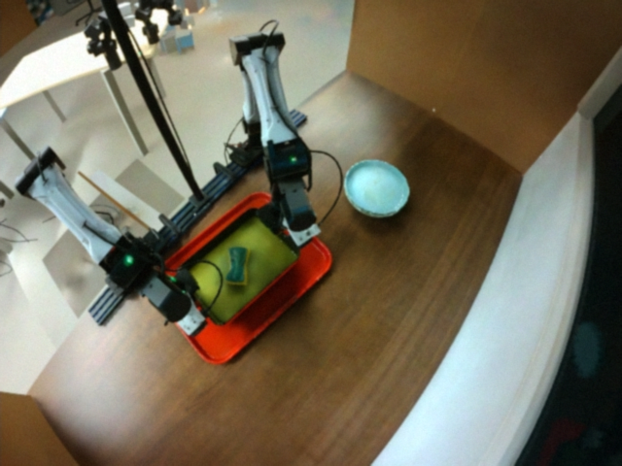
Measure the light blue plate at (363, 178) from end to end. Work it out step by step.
Real span ~ 18.4 cm
Edge pixels: (354, 165), (399, 209)
Span in pixels = sqrt((399 - 354)**2 + (209 - 165)**2) = 63 px
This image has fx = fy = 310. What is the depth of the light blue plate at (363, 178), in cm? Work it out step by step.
Depth = focal length * real span / span in pixels = 310 * 18.4 / 63 = 90.5 cm
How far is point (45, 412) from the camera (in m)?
0.550
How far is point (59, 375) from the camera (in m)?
0.606
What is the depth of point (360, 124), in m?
1.006
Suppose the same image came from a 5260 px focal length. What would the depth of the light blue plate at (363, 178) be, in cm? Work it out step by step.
Depth = focal length * real span / span in pixels = 5260 * 18.4 / 63 = 1536.3 cm
